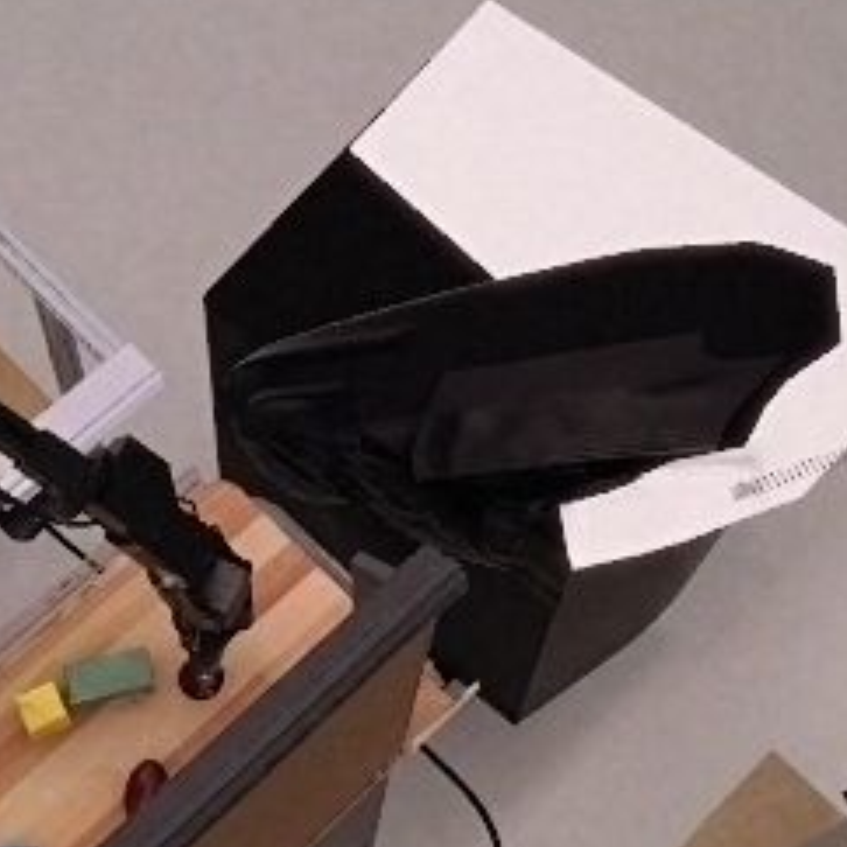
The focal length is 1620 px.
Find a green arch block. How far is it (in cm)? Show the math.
Pixel: (134, 677)
Endpoints: (67, 691), (152, 668)
Size in the image = √((152 - 67)² + (691 - 668)²) = 88 px
Real size ≈ 6.3 cm
Distance = focal length · real size / size in the image = 1620 · 6.3 / 88 = 116.0 cm
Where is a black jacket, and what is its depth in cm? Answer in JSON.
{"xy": [530, 393], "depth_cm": 130.3}
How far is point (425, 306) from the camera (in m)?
1.36
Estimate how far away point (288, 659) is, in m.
1.20
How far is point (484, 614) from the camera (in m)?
1.53
